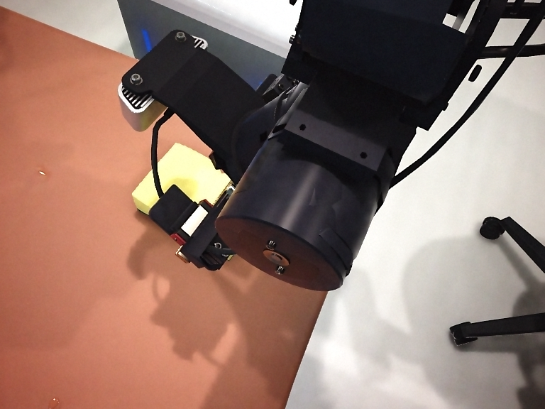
Depth of pixel <469, 138> minus depth of pixel <47, 182>? Answer: 103.9 centimetres
What's the depth to pixel <248, 64>? Answer: 74.1 centimetres
From the camera, how far is the black chair at <499, 326>? Answer: 100.9 centimetres
Camera-to-pixel <13, 291> range? Answer: 34.5 centimetres
If I drew a straight line from the black chair at <499, 326> to pixel <203, 164>, how long would it be? Answer: 93.3 centimetres
